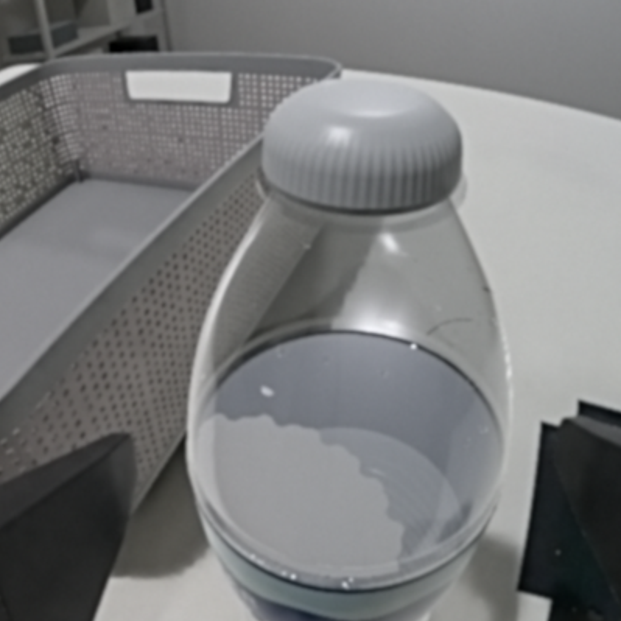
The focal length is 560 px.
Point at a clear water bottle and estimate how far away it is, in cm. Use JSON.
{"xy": [335, 533], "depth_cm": 8.0}
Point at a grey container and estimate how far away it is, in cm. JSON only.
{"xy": [45, 371], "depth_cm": 15.6}
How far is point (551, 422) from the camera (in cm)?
27.4
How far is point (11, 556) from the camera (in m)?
0.063
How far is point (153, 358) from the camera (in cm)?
22.4
